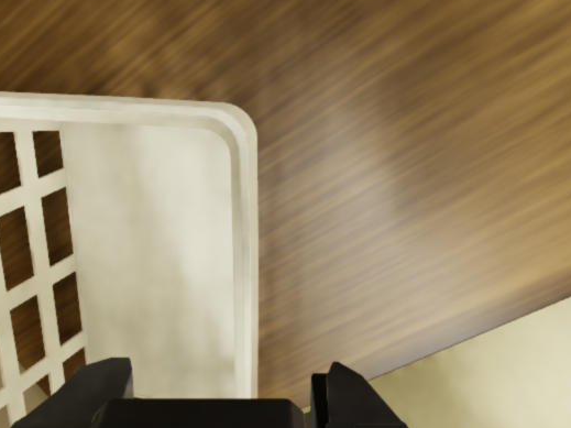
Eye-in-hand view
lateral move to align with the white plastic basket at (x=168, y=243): Left 2.1 cm
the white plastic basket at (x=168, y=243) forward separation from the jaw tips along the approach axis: 7.0 cm
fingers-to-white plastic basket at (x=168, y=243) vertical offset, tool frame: Up 1.0 cm
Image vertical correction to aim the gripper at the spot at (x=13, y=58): Up
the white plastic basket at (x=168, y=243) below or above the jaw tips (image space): Above
